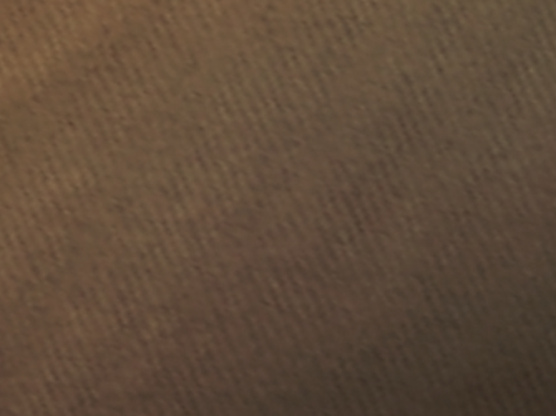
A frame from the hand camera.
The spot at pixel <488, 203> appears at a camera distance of 4.8 in.
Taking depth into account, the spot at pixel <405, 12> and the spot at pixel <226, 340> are 1.6 in apart.
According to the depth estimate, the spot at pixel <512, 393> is 4.8 in from the camera.
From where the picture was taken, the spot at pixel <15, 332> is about 4.8 in away.
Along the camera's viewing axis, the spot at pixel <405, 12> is 4.8 in out.
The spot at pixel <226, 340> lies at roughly 4.8 in from the camera.
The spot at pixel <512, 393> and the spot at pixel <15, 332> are 2.1 in apart.
